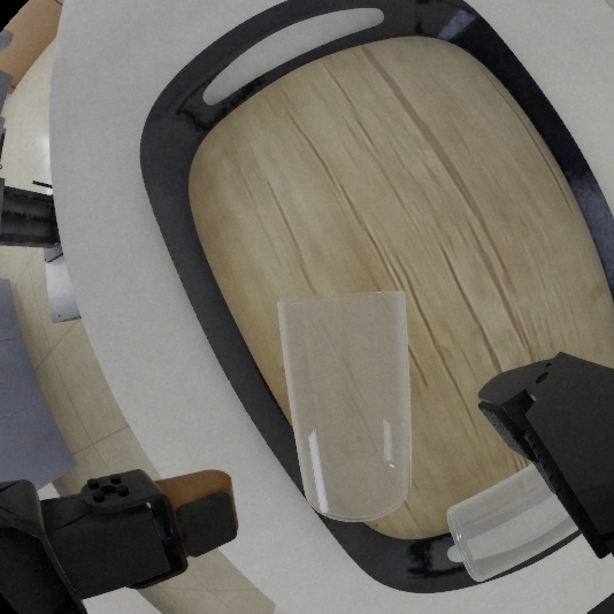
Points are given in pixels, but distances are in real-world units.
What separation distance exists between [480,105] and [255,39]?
0.165m

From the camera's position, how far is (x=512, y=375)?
76 mm

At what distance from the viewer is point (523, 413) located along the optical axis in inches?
2.43

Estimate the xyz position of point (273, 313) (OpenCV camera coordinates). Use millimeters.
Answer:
(-22, 4, 201)

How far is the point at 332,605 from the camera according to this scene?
22.3 centimetres

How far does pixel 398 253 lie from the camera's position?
0.180m

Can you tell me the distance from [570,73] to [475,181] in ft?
0.560

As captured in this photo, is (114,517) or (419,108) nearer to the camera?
(114,517)

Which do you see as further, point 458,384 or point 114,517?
point 458,384

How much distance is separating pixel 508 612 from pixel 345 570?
244 millimetres

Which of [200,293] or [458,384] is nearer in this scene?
[458,384]

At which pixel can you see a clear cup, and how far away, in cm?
(340, 439), 13.0 cm

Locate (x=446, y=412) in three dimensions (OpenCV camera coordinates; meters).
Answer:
(0.091, 0.070, 0.180)

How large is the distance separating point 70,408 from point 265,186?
5.966 ft

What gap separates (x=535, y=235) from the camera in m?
0.158

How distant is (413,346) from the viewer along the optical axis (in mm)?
182

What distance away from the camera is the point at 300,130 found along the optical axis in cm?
18.8

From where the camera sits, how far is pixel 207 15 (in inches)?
8.00
